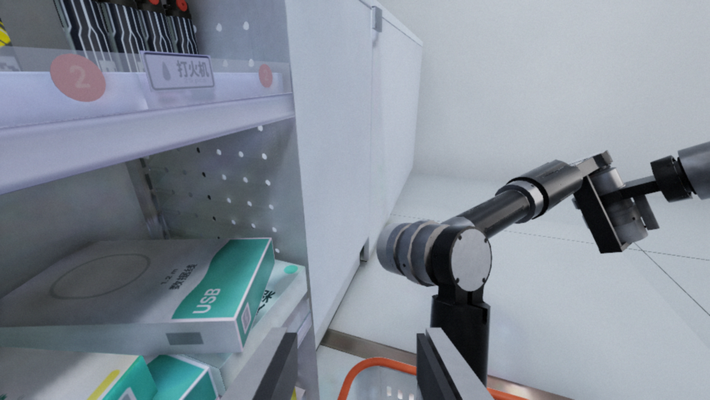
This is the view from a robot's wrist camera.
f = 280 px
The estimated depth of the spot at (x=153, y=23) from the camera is 7.5 inches.
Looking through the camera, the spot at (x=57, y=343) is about 7.2 inches away.
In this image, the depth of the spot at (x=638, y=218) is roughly 15.4 inches.
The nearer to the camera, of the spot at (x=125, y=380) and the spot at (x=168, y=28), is the spot at (x=125, y=380).
